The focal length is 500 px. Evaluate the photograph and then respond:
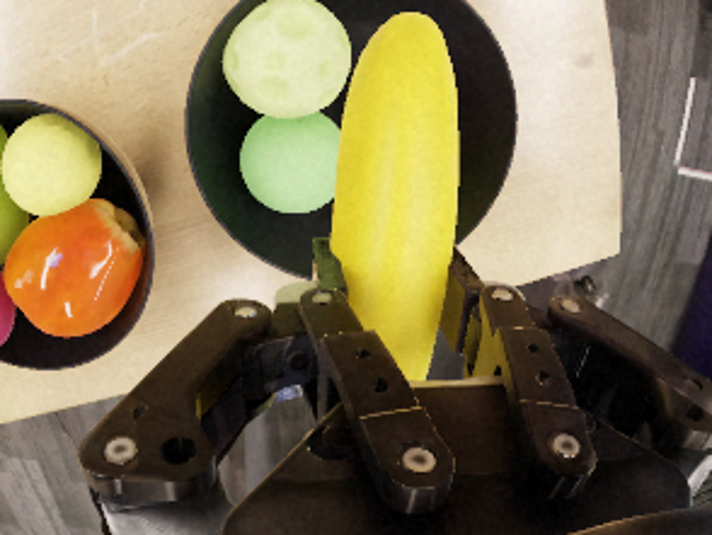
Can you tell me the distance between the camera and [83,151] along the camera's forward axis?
9.10 inches

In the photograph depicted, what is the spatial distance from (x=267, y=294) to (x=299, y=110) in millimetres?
149

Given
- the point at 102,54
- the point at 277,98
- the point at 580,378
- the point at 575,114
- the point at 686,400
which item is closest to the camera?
the point at 686,400

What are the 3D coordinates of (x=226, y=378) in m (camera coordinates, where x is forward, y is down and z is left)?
(0.097, 0.023, 0.026)

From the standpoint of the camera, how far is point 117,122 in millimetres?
273

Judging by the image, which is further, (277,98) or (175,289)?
(175,289)

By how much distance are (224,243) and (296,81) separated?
0.140 m

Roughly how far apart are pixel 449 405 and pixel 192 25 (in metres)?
0.261

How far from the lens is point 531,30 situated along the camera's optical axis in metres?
0.289

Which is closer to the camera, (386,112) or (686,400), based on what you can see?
(686,400)

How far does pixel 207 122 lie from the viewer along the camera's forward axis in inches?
9.70

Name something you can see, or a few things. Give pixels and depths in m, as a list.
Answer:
- yellow banana (412,173): 0.133 m
- pale green ball (308,47): 0.209 m
- yellow ball (56,180): 0.221 m
- orange-red toy fruit (85,260): 0.234 m

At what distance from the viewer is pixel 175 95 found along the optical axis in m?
0.273

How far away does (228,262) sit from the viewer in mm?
326

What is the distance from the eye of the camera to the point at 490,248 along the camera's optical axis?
0.354m

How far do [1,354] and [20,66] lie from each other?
18.6 cm

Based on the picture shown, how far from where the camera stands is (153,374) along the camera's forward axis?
0.288 ft

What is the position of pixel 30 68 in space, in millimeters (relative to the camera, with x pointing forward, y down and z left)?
(245, -128, 198)
